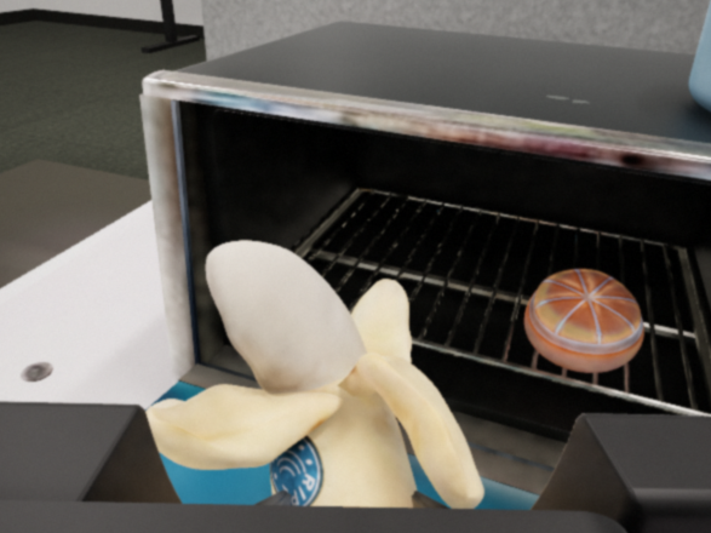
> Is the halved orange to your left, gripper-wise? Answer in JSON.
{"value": false}
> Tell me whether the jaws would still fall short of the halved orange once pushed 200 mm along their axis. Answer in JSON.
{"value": false}
